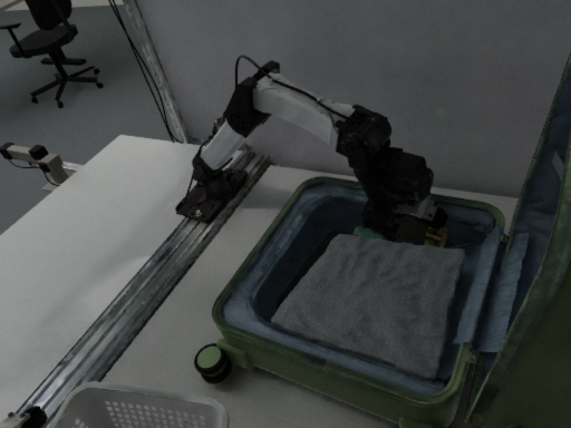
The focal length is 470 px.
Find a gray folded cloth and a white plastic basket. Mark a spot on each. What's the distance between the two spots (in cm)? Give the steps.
Gray folded cloth: at (403, 285), depth ≈ 76.0 cm
White plastic basket: at (90, 412), depth ≈ 74.2 cm
Difference across the image ≈ 53.9 cm
Depth difference = 76.0 - 74.2 = 1.8 cm
Straight-line distance = √(difference across the image² + depth difference²) = √(53.9² + 1.8²) = 53.9 cm
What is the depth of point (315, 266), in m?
0.827
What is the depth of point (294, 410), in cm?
76.6
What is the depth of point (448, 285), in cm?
74.6
